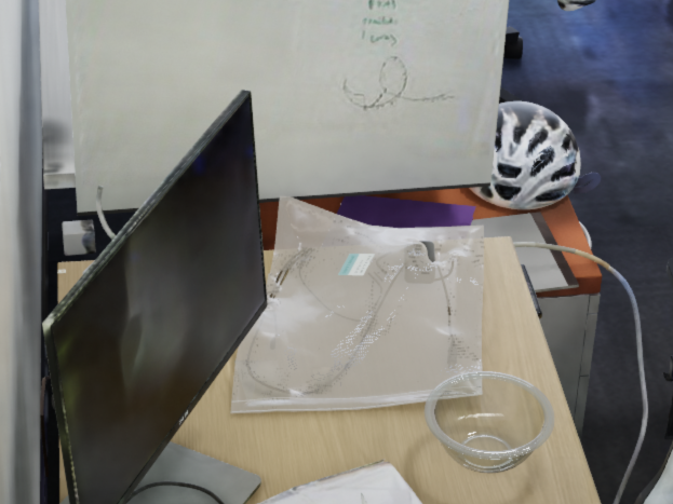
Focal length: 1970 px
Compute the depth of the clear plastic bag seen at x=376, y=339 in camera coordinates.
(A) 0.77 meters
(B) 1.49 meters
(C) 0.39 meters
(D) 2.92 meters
(D)
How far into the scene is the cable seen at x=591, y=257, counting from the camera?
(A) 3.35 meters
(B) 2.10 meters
(A)
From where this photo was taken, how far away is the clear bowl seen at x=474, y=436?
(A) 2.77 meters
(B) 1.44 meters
(A)
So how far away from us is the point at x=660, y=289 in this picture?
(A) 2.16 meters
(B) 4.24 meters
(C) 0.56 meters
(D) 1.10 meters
(B)
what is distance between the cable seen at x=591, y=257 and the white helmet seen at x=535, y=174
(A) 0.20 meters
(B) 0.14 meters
(A)
